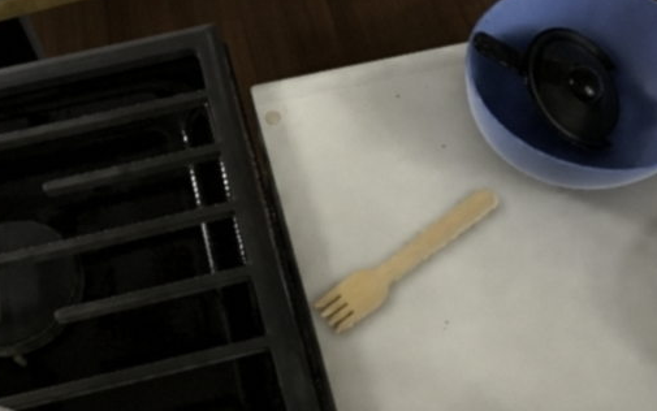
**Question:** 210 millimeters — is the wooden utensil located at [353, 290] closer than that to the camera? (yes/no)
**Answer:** no

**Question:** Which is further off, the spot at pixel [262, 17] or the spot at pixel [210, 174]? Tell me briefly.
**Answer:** The spot at pixel [262, 17] is farther.

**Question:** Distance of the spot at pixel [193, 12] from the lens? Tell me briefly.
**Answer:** The camera is 1831 millimeters from the spot at pixel [193, 12].

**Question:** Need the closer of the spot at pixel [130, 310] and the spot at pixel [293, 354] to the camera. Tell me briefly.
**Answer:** The spot at pixel [293, 354] is closest.

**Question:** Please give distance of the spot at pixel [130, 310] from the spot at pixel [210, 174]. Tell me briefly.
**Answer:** Roughly 124 millimeters.

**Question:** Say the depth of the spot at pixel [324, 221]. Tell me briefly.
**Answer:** About 536 millimeters from the camera.

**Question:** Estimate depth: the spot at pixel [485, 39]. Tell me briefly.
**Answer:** It's roughly 541 millimeters from the lens.

